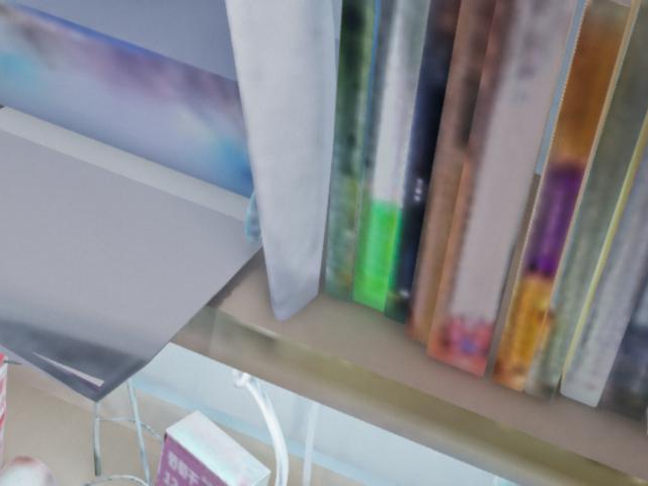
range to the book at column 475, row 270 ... 17.7 inches
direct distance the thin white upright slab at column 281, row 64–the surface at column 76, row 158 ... 7.0 inches
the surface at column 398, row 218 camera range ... 18.7 inches
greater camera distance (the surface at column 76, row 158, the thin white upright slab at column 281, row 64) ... The surface at column 76, row 158
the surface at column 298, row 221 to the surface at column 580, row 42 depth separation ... 3.6 inches
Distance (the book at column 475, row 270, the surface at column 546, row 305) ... 1.6 inches
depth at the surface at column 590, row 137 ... 15.8 inches
